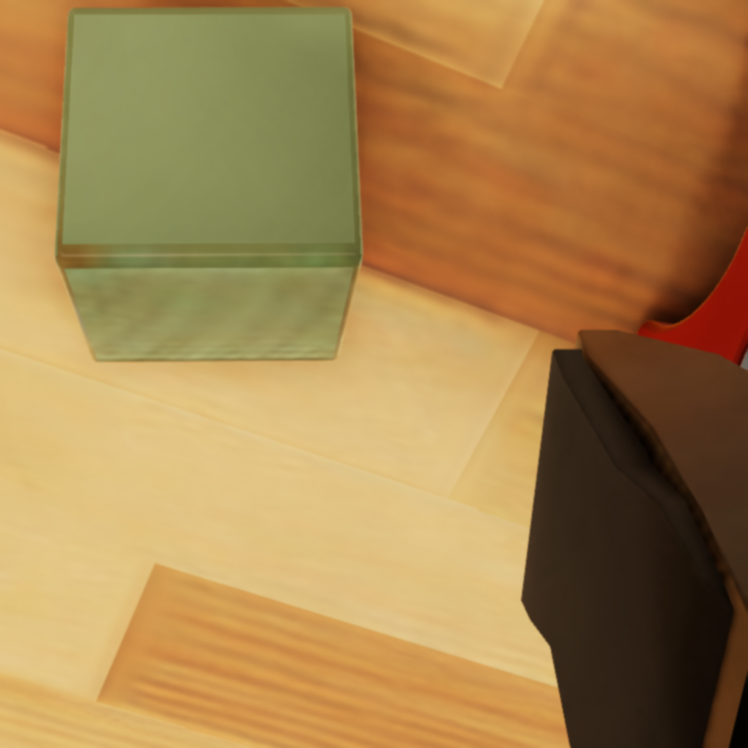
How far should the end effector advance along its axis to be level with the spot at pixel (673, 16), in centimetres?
7.7 centimetres along the approach axis.
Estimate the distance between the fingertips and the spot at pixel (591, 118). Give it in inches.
The fingertips are 3.6 inches from the spot at pixel (591, 118).
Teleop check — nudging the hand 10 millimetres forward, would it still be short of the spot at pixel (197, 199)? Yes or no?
yes
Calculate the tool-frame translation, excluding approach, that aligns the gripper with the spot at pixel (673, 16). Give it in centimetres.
To line the gripper up with the spot at pixel (673, 16) in its own frame, it should move 6.0 centimetres to the right and 2.2 centimetres up.
